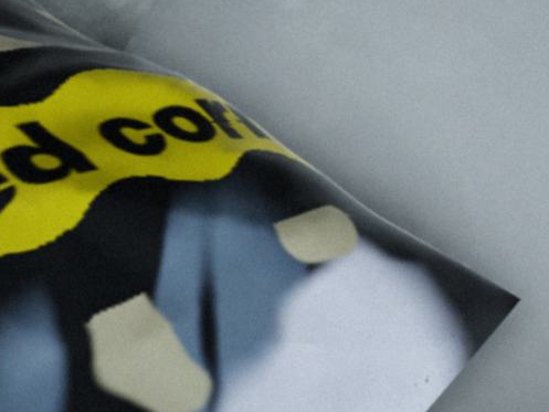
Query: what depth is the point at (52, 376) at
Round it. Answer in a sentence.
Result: From the lens, the point at (52, 376) is about 10 centimeters away.
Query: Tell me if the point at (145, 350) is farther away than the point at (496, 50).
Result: No
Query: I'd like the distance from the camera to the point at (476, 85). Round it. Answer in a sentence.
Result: From where the picture was taken, the point at (476, 85) is about 17 centimeters away.
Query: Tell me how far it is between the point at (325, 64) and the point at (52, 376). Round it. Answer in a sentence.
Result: From the point at (325, 64) to the point at (52, 376) it is 11 centimeters.
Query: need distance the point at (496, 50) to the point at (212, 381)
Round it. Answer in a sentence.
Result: The distance of the point at (496, 50) from the point at (212, 381) is about 12 centimeters.
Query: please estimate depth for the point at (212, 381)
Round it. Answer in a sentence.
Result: The z-distance from the camera to the point at (212, 381) is 10 centimeters.
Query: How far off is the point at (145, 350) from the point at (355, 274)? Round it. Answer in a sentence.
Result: The point at (355, 274) and the point at (145, 350) are 4 centimeters apart.
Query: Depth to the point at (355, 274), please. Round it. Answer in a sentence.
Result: The camera is separated from the point at (355, 274) by 11 centimeters.
